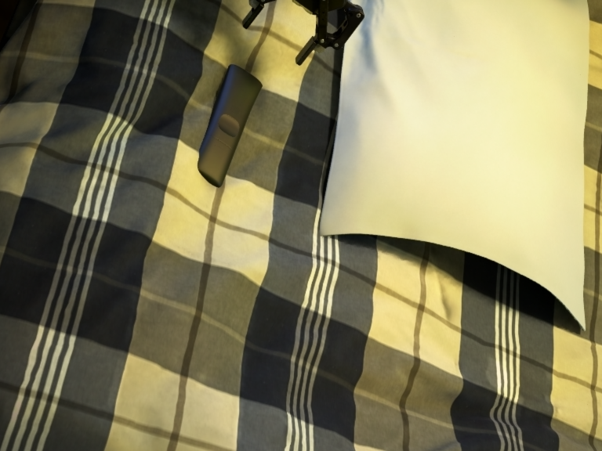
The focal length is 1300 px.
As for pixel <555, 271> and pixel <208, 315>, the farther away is pixel <555, 271>.
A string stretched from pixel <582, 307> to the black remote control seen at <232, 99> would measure 0.6 m.
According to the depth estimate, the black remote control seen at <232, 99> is 1.7 m from the camera.
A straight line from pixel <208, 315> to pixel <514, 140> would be 0.6 m long.
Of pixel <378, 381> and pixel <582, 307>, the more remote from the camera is pixel <582, 307>.
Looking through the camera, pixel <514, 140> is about 1.8 m away.
